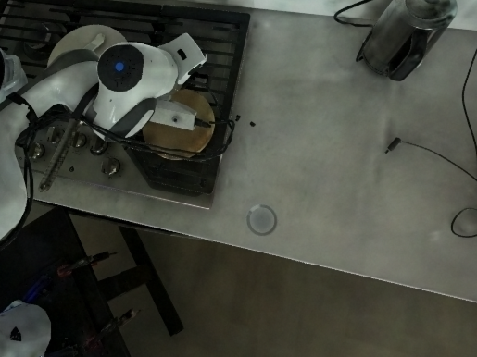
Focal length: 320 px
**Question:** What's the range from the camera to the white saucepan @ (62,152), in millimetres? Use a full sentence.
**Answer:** The distance between the camera and the white saucepan @ (62,152) comes out to 682mm.

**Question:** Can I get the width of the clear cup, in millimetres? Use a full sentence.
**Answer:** The real-world width of the clear cup is close to 73mm.

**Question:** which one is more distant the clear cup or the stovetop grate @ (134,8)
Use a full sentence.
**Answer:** Ranking the clear cup and the stovetop grate @ (134,8) by depth, the farther comes out as the stovetop grate.

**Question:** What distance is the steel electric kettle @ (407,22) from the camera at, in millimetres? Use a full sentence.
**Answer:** In camera coordinates, the steel electric kettle @ (407,22) has a depth of 628mm.

